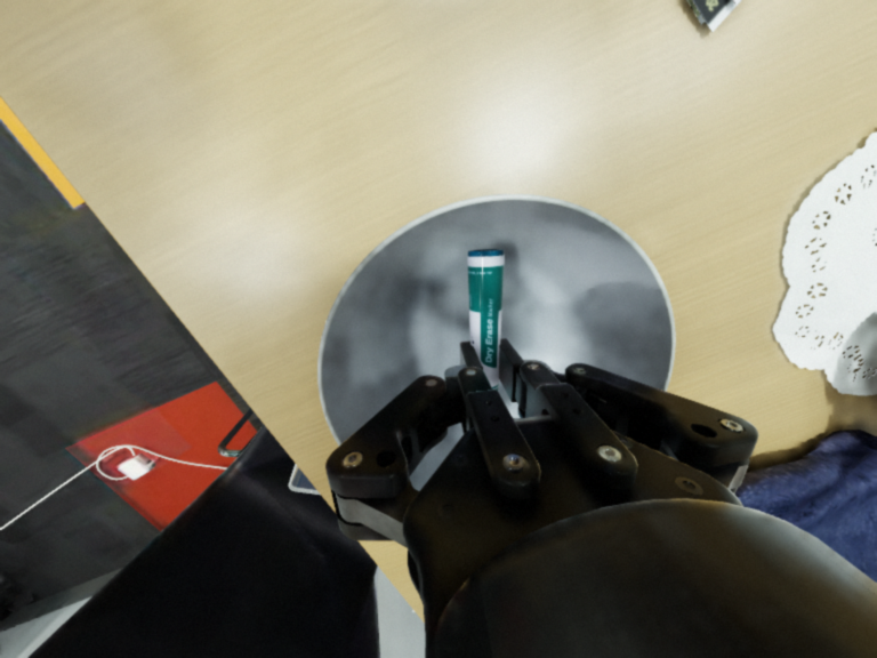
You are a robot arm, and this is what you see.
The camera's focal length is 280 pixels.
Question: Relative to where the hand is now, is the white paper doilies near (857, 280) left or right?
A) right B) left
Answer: A) right

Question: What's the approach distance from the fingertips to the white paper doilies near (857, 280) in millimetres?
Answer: 24mm.

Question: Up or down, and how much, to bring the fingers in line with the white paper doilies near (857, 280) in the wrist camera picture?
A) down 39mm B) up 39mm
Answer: B) up 39mm

